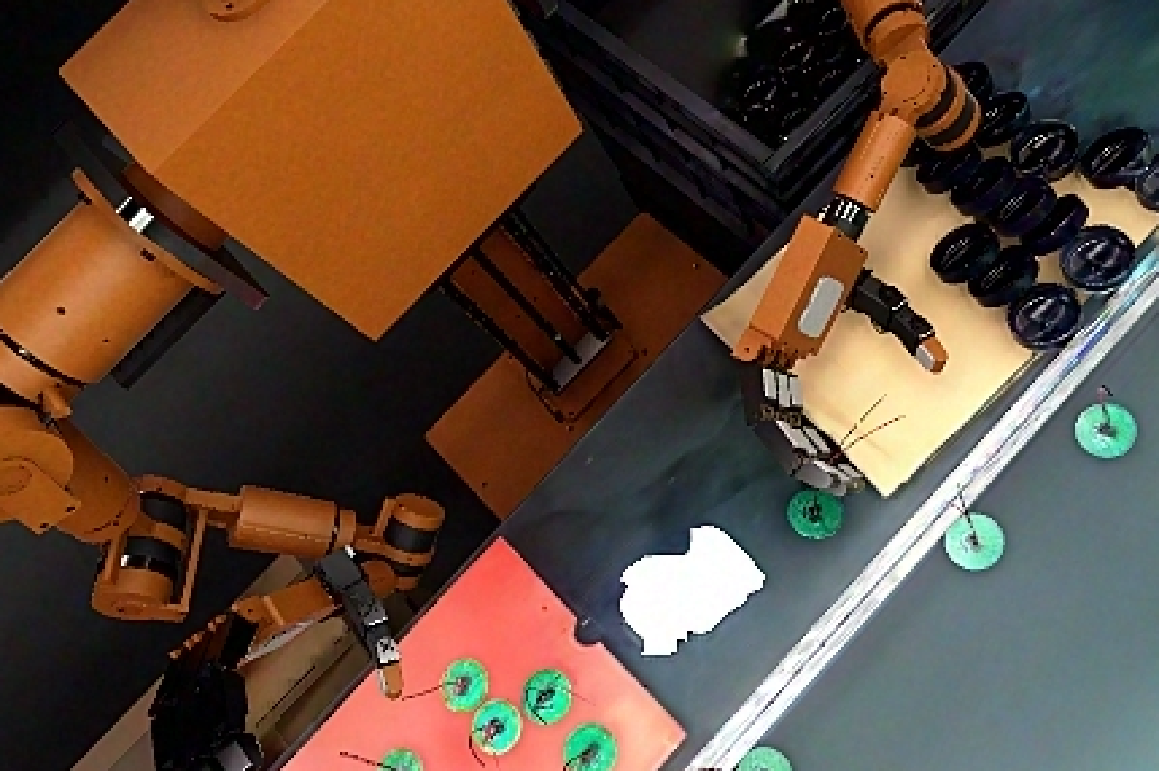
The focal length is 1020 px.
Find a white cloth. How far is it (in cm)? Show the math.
Location: (672, 607)
Endpoints: (629, 622), (742, 552)
Size in pixels = sqrt((742 - 629)**2 + (622 - 552)**2) = 133 px
True size ~ 14.7 cm
Depth = focal length * true size / size in pixels = 1020 * 14.7 / 133 = 112.7 cm
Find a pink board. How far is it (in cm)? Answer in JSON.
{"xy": [505, 599], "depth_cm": 117.3}
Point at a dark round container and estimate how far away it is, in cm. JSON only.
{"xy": [1039, 319], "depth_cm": 111.5}
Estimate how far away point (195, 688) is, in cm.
95.2
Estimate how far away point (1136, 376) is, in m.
1.08
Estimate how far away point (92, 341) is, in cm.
80.8
